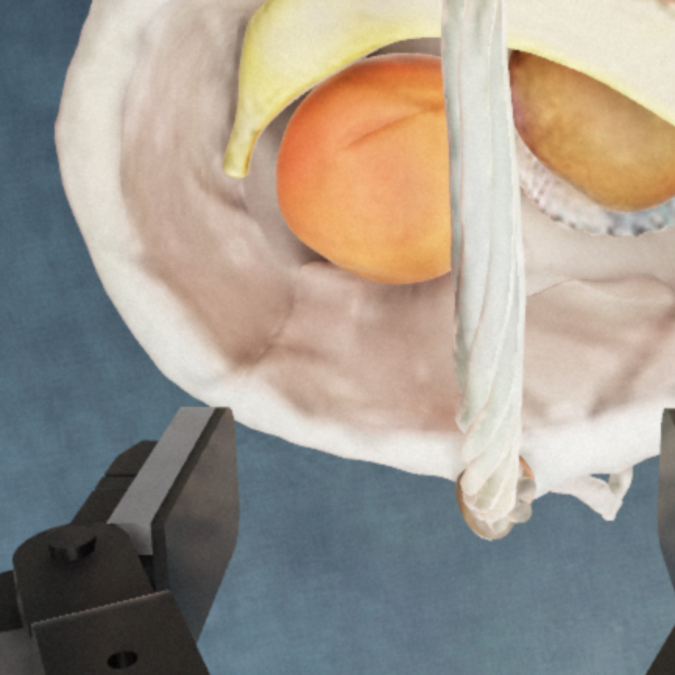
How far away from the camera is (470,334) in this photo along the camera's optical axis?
217 mm

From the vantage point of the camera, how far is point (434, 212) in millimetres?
342

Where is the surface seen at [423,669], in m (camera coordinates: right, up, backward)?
(0.038, -0.141, -0.507)

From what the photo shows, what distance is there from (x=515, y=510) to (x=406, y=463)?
0.04 meters

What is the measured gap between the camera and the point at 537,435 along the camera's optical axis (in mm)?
333

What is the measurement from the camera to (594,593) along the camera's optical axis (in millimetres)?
486

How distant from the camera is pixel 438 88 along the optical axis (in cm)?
34.4

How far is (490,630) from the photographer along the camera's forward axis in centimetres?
49.7

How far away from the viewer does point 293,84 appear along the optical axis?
34.4 cm

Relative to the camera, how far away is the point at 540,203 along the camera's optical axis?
1.271 ft

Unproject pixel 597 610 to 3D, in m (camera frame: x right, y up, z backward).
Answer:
(0.110, -0.114, -0.489)

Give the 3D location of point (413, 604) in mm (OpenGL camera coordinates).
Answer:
(33, -111, -496)

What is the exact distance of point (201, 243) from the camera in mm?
355
